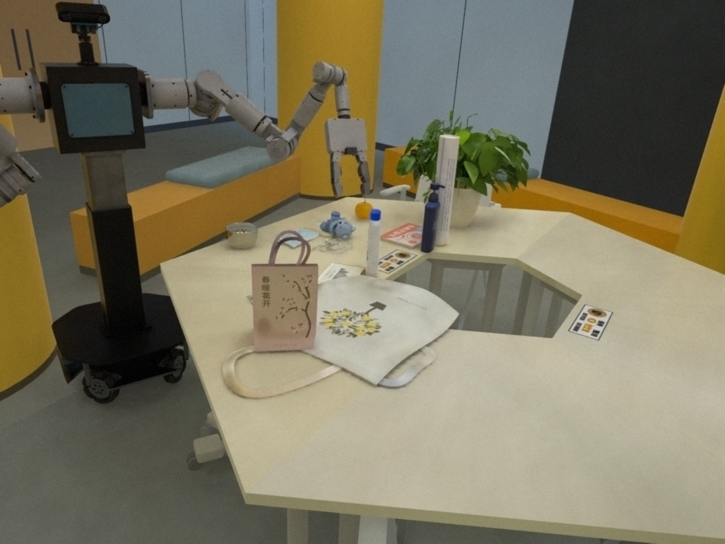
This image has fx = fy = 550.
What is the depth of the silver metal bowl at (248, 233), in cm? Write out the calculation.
True size ≈ 10.8 cm
Edges: (225, 235), (258, 235)
Size in the image = 258 - 225 = 33 px
Depth = focal length · true size / size in the image = 550 · 10.8 / 33 = 180.0 cm
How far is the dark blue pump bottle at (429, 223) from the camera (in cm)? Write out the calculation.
True size ≈ 17.6 cm
Edges: (426, 252), (432, 202)
Size in the image = √((432 - 426)² + (252 - 202)²) = 50 px
Depth = focal length · true size / size in the image = 550 · 17.6 / 50 = 193.6 cm
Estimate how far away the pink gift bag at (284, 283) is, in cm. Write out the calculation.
True size ≈ 28.0 cm
Edges: (283, 231), (287, 350)
Size in the image = √((287 - 283)² + (350 - 231)²) = 119 px
Depth = focal length · true size / size in the image = 550 · 28.0 / 119 = 129.4 cm
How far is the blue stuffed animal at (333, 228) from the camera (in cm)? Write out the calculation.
True size ≈ 11.6 cm
Edges: (322, 236), (348, 218)
Size in the image = √((348 - 322)² + (236 - 218)²) = 32 px
Depth = focal length · true size / size in the image = 550 · 11.6 / 32 = 199.4 cm
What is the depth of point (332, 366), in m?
1.241
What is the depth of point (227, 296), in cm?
153.5
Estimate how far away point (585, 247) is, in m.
2.053
